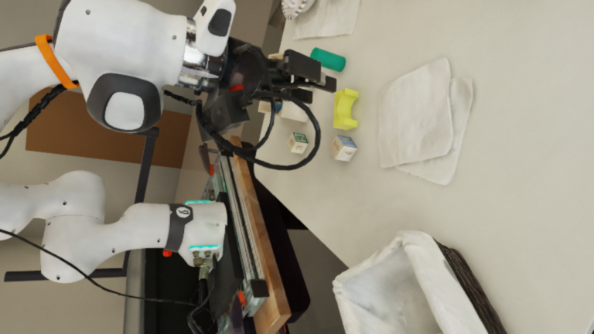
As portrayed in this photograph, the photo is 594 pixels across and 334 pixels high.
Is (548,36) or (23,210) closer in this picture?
(548,36)

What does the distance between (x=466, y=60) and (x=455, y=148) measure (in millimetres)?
104

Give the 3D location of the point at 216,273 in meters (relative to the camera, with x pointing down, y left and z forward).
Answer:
(0.280, 0.211, 0.872)

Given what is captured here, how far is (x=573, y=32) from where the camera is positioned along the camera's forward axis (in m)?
0.297

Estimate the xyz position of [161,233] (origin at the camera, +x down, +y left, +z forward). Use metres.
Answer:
(0.159, 0.326, 0.794)

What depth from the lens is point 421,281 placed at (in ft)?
0.982

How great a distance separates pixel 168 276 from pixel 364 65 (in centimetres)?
82.8

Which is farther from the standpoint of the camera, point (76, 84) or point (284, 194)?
point (284, 194)

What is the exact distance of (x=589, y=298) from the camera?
26.7cm

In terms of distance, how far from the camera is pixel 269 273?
29.35 inches

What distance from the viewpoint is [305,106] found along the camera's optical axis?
0.322 metres

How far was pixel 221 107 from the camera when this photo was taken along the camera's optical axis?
0.389 meters

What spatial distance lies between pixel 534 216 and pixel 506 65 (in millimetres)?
157

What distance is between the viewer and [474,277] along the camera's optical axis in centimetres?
34.4

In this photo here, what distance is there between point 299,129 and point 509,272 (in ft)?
1.585

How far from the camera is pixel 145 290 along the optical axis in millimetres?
916
